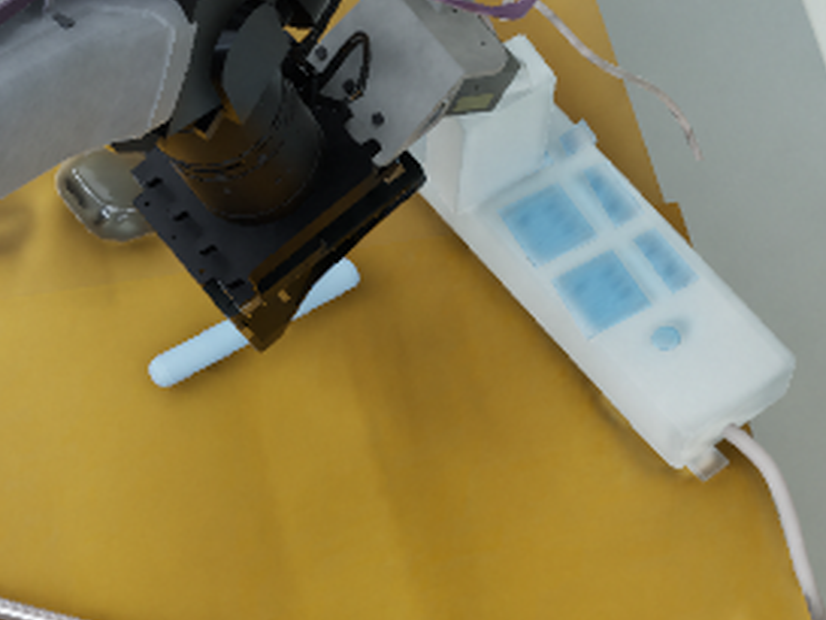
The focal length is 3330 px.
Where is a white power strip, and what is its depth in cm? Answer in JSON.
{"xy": [630, 261], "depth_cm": 145.1}
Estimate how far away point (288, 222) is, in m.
1.335
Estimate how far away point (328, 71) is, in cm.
134.3
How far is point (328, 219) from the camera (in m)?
1.339
